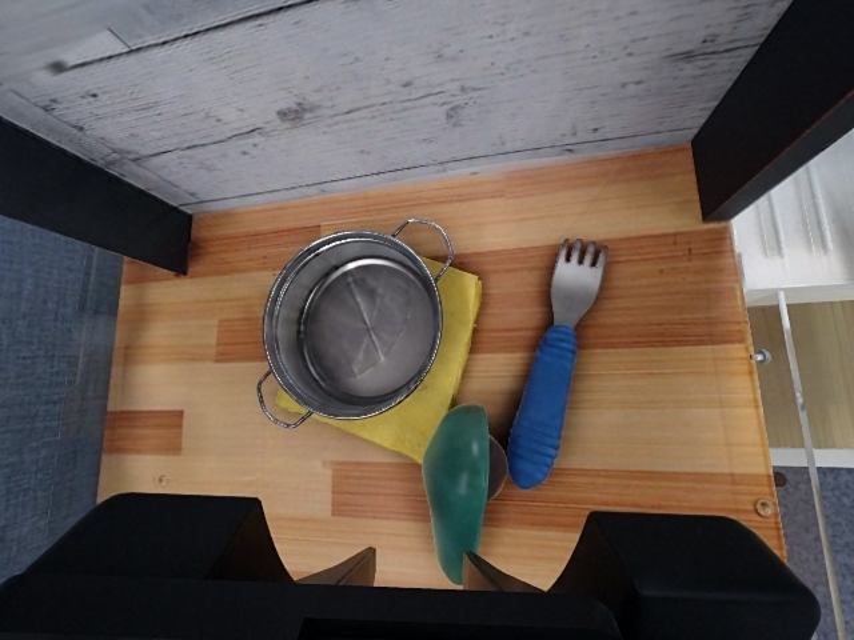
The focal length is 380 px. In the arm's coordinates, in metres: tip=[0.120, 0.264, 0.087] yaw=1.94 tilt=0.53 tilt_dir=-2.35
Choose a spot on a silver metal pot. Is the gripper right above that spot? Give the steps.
Silver metal pot: pixel (335, 336)
Spot straight below the gripper: (435, 529)
Gap right in the image ~ -0.070 m
Gap up in the image ~ 0.089 m
Image right, in the arm's axes = (cos(yaw), sin(yaw)) = (cos(1.94), sin(1.94)) = (-0.361, 0.933)
Image up, in the arm's axes = (-sin(yaw), cos(yaw)) = (-0.933, -0.361)
Move = gap right * image right + gap up * image up = -0.070 * (-0.361, 0.933) + 0.089 * (-0.933, -0.361) = (-0.058, -0.097) m
Goal = tip + move = (0.120, 0.264) + (-0.058, -0.097) = (0.062, 0.167) m
Length of the move = sqrt((-0.058)**2 + (-0.097)**2) = 0.113 m
Lined up (within 0.02 m)? 0.113 >= 0.02, so no
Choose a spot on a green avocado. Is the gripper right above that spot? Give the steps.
Green avocado: pixel (459, 490)
Spot straight below the gripper: (435, 529)
Gap right in the image ~ 0.013 m
Gap up in the image ~ 0.022 m
Image right, in the arm's axes = (cos(yaw), sin(yaw)) = (cos(1.94), sin(1.94)) = (-0.361, 0.933)
Image up, in the arm's axes = (-sin(yaw), cos(yaw)) = (-0.933, -0.361)
Move = gap right * image right + gap up * image up = 0.013 * (-0.361, 0.933) + 0.022 * (-0.933, -0.361) = (-0.025, 0.004) m
Goal = tip + move = (0.120, 0.264) + (-0.025, 0.004) = (0.095, 0.268) m
Length of the move = sqrt((-0.025)**2 + 0.004**2) = 0.025 m
Lined up (within 0.02 m)? 0.025 >= 0.02, so no
